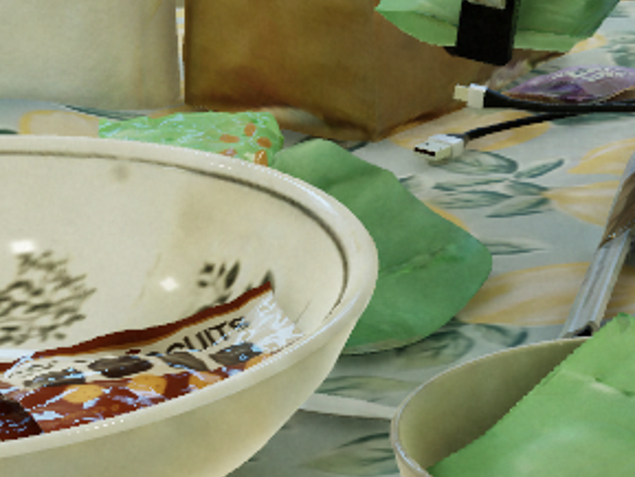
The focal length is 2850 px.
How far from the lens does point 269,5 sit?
133.4 centimetres

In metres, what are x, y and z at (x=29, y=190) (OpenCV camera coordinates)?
(-0.111, -0.019, 1.095)

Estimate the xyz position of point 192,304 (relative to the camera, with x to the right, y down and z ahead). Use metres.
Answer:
(-0.046, 0.024, 1.042)

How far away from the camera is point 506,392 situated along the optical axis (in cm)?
88.2

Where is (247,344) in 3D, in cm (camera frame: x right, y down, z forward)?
(-2.4, 3.6, 97.2)

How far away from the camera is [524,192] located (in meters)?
1.246

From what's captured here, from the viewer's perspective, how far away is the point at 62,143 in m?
1.097

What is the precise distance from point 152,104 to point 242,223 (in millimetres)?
356

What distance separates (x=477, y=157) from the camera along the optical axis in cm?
129.8

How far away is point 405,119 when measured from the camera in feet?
4.387

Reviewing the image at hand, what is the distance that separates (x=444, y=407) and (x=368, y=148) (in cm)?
46.7

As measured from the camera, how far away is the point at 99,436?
0.818m

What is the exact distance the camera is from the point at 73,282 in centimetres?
107.5

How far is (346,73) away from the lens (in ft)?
4.319
